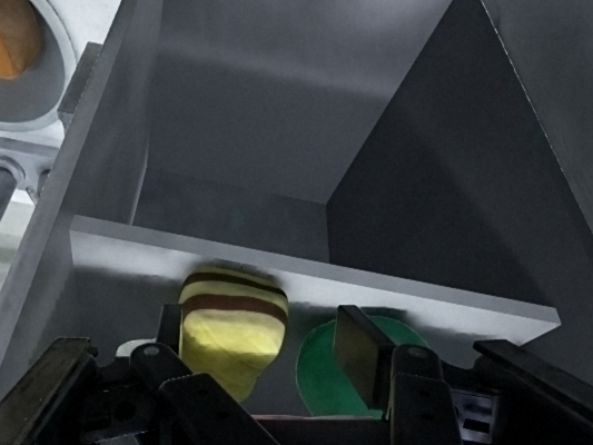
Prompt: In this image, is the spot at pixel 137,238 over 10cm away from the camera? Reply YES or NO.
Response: YES

